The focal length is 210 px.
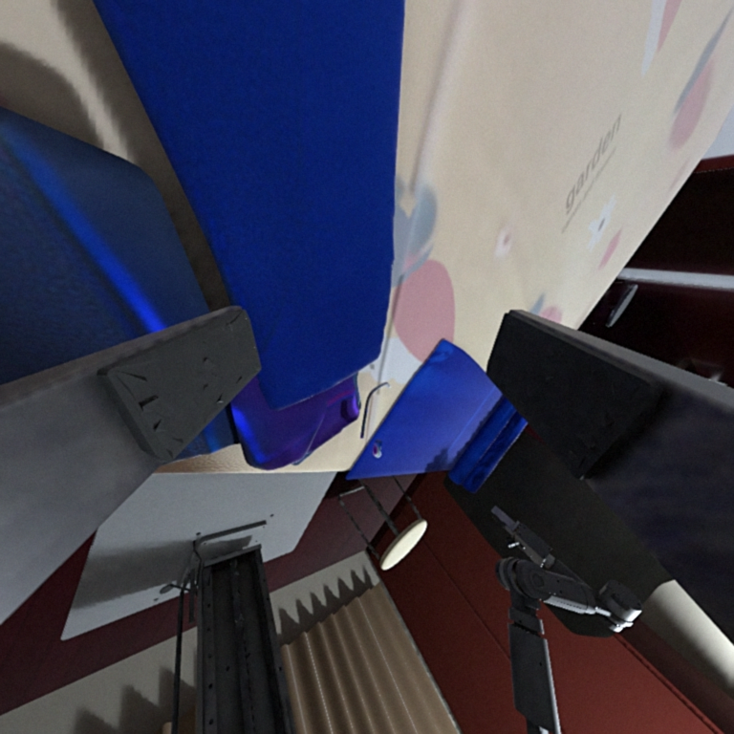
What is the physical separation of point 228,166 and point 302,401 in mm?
162

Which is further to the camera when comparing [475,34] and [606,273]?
[606,273]

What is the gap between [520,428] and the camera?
24.70 inches

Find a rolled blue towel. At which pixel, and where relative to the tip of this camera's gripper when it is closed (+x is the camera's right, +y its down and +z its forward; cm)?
(498, 451), offset (38.8, 26.0, 55.2)

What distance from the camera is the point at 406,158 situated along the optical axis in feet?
0.651

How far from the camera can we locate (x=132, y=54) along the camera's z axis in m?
0.087

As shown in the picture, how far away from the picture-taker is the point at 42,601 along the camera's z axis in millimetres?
694

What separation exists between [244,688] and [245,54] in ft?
2.772

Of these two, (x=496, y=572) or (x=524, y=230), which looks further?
(x=496, y=572)

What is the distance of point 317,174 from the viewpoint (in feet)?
0.424

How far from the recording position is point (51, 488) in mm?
31

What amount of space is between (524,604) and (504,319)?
0.816 meters

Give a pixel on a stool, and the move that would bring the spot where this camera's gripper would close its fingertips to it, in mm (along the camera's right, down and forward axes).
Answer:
[399, 546], offset (163, 905, 983)

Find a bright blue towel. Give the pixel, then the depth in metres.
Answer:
[451,403], 0.463 metres

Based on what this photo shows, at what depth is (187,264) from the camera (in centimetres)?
12.6

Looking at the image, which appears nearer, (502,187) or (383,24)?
(383,24)

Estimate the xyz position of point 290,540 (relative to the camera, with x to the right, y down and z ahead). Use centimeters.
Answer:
(-28.5, 64.1, 78.5)

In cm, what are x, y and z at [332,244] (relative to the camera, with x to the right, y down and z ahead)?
(-2.4, -8.5, 14.7)

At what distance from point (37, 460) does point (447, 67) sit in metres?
0.329

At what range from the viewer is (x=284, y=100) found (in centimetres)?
11.1
